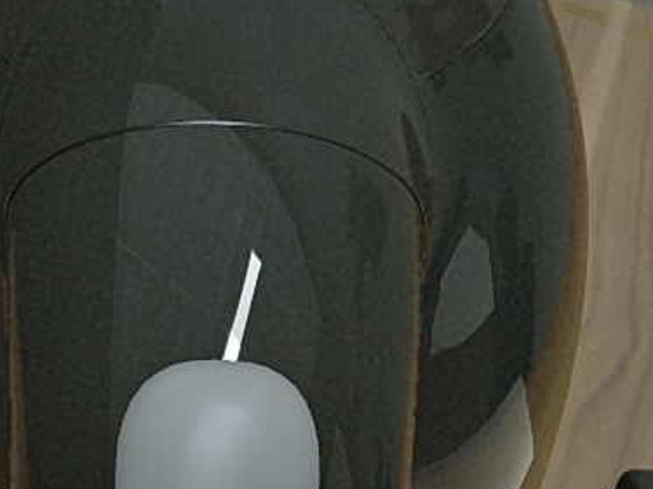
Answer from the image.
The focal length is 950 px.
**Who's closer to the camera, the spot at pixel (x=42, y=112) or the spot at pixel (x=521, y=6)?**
spot at pixel (x=42, y=112)

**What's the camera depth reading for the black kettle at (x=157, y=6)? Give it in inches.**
3.9

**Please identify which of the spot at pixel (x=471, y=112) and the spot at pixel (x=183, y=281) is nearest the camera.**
spot at pixel (x=183, y=281)

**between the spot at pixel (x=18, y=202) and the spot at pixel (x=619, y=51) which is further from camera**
spot at pixel (x=619, y=51)

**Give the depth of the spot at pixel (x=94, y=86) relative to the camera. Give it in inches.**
3.7

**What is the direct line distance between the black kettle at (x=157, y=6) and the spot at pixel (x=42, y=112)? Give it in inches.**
0.7

